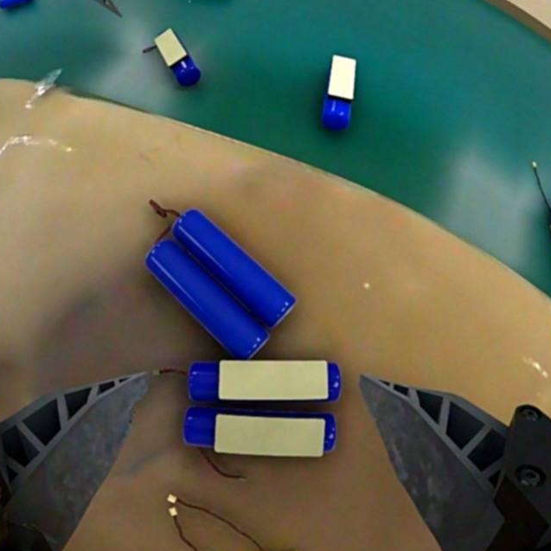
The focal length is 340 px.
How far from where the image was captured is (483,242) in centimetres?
19.8

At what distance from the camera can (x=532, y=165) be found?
0.724 feet

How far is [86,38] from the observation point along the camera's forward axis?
0.242m

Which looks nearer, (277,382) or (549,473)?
(549,473)

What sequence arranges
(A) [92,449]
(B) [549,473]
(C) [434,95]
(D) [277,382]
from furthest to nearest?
(C) [434,95]
(D) [277,382]
(A) [92,449]
(B) [549,473]

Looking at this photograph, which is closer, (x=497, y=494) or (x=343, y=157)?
(x=497, y=494)

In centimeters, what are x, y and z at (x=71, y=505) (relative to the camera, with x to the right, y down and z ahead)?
(-4.6, 5.2, 5.5)

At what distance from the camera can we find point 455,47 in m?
0.256

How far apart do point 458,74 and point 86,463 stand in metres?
0.357

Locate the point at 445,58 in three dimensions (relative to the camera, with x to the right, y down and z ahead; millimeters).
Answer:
(160, -203, 248)

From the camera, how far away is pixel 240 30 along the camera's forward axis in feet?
0.795

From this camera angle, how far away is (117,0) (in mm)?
262

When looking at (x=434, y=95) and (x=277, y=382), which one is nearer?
(x=277, y=382)

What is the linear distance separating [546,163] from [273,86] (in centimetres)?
23.9

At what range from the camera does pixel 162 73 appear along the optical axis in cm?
22.5

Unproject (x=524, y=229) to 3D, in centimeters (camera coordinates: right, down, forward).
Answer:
(18.2, -3.6, 20.3)

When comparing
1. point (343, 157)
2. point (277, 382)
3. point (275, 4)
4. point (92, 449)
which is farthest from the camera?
point (275, 4)

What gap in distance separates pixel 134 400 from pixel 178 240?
7.7cm

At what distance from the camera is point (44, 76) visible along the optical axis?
0.195 meters

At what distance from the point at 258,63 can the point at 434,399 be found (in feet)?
0.825

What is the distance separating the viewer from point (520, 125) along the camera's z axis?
0.762 ft

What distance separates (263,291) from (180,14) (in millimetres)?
290

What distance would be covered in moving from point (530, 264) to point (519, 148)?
10.5cm
